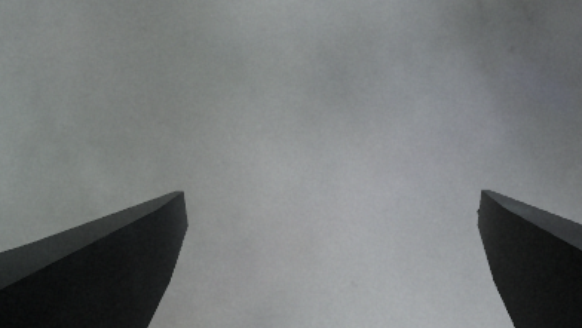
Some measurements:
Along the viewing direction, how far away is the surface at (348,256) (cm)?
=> Around 23.2 cm
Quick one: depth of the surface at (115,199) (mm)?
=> Around 236 mm
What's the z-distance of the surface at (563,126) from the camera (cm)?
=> Around 24.6 cm
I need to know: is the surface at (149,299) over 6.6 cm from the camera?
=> Yep
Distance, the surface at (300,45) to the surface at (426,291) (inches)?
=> Around 5.7 in
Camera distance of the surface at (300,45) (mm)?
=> Around 251 mm
